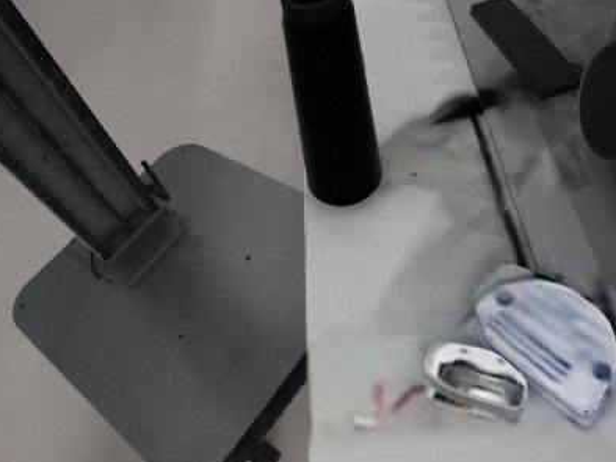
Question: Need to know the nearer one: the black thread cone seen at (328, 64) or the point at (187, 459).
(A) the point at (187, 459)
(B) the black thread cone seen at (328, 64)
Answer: B

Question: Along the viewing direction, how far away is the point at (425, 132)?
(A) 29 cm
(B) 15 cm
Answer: A

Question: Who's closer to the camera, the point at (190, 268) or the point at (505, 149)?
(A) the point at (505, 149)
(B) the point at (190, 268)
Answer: A

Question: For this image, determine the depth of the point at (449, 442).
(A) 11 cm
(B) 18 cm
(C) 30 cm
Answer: B

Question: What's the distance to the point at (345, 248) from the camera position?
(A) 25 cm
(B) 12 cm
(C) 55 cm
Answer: A

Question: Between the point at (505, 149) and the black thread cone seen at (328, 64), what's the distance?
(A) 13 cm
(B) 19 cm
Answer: A

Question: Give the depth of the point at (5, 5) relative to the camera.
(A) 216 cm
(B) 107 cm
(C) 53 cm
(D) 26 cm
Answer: C

